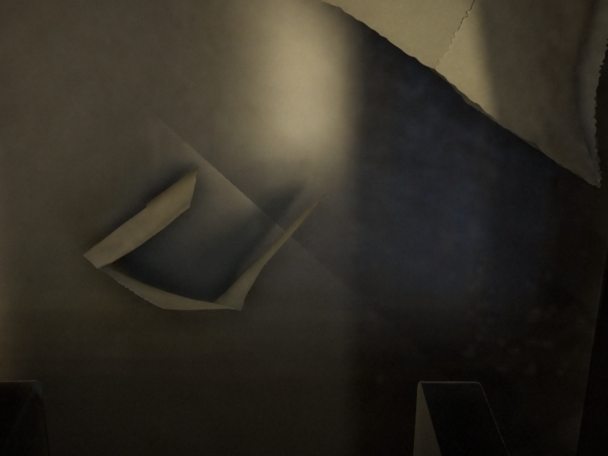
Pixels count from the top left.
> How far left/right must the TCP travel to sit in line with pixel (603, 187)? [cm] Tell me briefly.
I'd say 12.1 cm to the right.
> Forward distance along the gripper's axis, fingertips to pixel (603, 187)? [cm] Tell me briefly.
Looks like 19.5 cm.
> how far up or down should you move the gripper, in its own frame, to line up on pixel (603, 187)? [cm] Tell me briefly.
You'd move 2.9 cm down.
